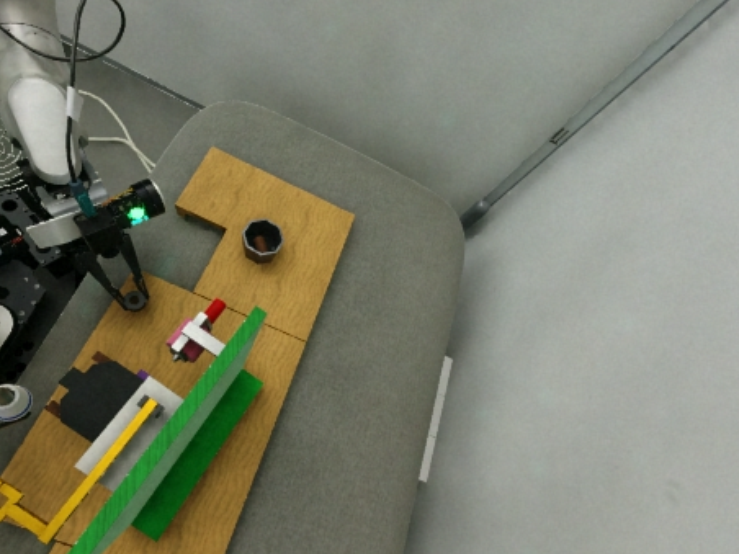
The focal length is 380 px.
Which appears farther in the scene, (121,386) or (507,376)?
(507,376)

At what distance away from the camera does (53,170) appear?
12.62 inches

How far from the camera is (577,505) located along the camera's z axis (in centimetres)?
44.7

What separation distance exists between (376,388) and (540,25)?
612mm

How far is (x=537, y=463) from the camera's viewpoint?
0.52 meters

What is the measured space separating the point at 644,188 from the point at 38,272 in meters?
1.00

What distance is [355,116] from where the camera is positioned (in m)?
0.88

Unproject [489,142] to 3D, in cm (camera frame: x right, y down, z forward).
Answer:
(22.4, -25.8, 86.4)

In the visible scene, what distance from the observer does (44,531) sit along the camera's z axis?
0.16 meters

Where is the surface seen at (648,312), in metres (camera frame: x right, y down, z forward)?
(0.312, 0.051, 0.504)

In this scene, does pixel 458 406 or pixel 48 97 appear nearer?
pixel 48 97

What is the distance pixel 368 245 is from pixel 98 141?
0.76 m

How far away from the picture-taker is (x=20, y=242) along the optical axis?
24.06 inches

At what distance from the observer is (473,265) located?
977 mm

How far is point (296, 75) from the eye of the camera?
0.83 meters

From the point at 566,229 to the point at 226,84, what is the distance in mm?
769
